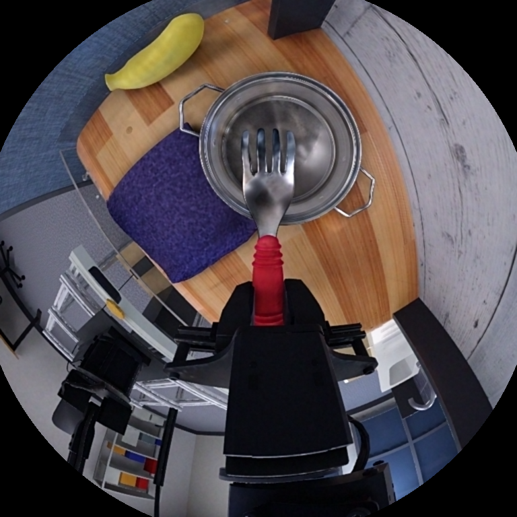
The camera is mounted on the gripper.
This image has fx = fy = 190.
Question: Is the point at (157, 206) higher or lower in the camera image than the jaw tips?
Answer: Higher.

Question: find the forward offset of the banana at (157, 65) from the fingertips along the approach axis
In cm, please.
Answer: About 1.8 cm.

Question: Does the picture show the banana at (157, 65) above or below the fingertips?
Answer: Above.

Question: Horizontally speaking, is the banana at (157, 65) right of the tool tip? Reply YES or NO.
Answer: NO

